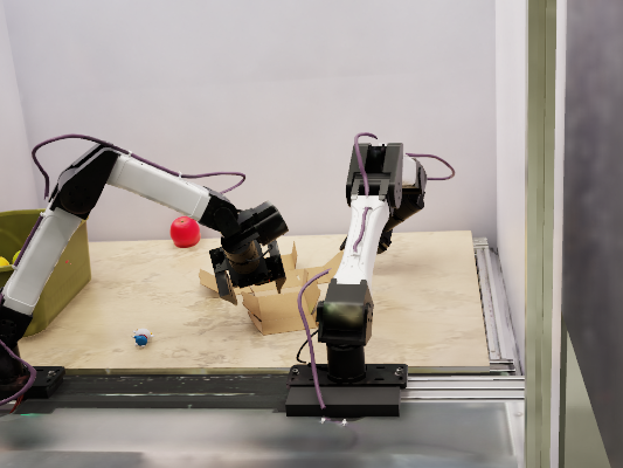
<question>What is the true 3D distance from the surface at (214, 330) to the red apple at (187, 238)?</question>
<answer>The distance separating the surface at (214, 330) and the red apple at (187, 238) is roughly 0.51 m.</answer>
<question>What is the true 3D distance from the surface at (136, 235) to the surface at (506, 18)?</question>
<answer>The distance separating the surface at (136, 235) and the surface at (506, 18) is roughly 1.13 m.</answer>
<question>What is the true 3D distance from the surface at (206, 98) to the surface at (430, 78)?</question>
<answer>The distance separating the surface at (206, 98) and the surface at (430, 78) is roughly 0.56 m.</answer>
<question>What is the true 3D distance from the surface at (383, 390) to the surface at (53, 62)?</question>
<answer>The distance separating the surface at (383, 390) and the surface at (53, 62) is roughly 1.28 m.</answer>
<question>Depth order question: does the surface at (53, 62) come after the surface at (214, 330) going away from the camera? (Y/N)</question>
<answer>Y</answer>
<question>How far off is the red apple at (187, 238) from whoever took this picture?</question>
<answer>The scene depth at the red apple at (187, 238) is 2.13 m.</answer>
<question>the depth at the surface at (136, 235)?</question>
<answer>From where the picture was taken, the surface at (136, 235) is about 2.24 m away.</answer>
<question>In terms of distance to the camera, which is greater: the surface at (206, 98) or the surface at (506, 18)?</question>
<answer>In terms of distance to the camera, between the surface at (206, 98) and the surface at (506, 18) the larger belongs to the surface at (206, 98).</answer>
